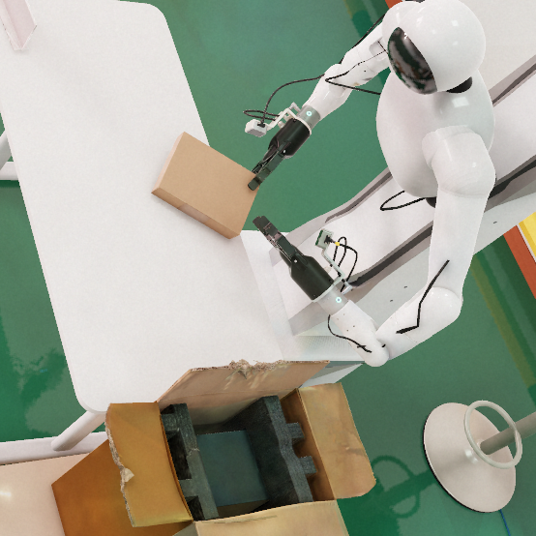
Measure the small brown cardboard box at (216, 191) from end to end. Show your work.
Physical span ~ 24.9 cm
Opposite edges: (165, 160), (249, 211)
Span in the image = sqrt((249 - 165)**2 + (211 - 160)**2) = 98 px
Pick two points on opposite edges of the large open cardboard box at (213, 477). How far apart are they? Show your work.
Physical span ~ 76.9 cm
Opposite edges: (57, 505), (365, 450)
Span in the image = sqrt((365 - 57)**2 + (505 - 450)**2) = 313 px
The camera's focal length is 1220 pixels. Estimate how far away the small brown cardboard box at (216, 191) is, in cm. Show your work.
Distance = focal length * physical span / span in the image = 1220 * 24.9 / 98 = 310.0 cm
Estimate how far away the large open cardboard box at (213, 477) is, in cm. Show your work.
Distance = focal length * physical span / span in the image = 1220 * 76.9 / 313 = 299.7 cm
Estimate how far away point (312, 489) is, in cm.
283.7
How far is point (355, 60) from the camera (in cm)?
318.5
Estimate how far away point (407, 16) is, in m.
2.52
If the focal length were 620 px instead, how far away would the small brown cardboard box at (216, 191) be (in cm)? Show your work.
Distance = focal length * physical span / span in the image = 620 * 24.9 / 98 = 157.5 cm
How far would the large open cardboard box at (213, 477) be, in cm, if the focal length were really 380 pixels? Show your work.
Distance = focal length * physical span / span in the image = 380 * 76.9 / 313 = 93.4 cm
